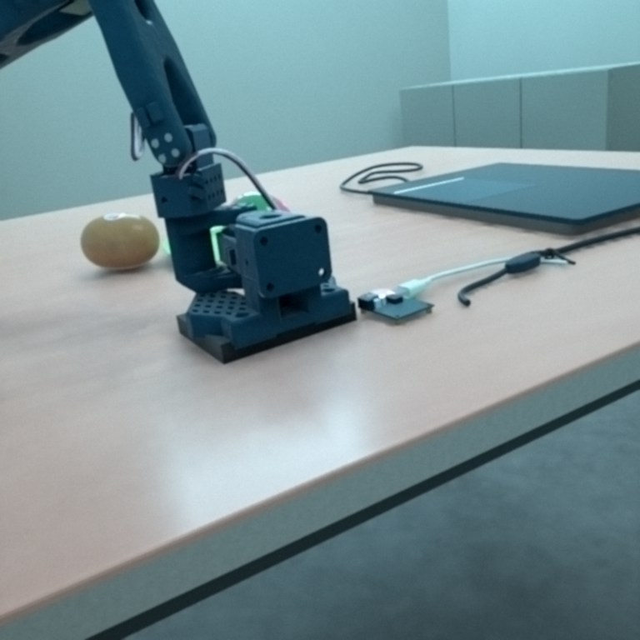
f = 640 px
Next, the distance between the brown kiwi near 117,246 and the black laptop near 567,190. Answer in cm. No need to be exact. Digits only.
47
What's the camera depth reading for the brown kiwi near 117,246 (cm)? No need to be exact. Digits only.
63
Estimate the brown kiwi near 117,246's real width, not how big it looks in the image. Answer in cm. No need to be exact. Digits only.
8
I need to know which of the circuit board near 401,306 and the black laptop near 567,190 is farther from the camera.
black laptop
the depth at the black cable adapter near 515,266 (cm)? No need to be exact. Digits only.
48
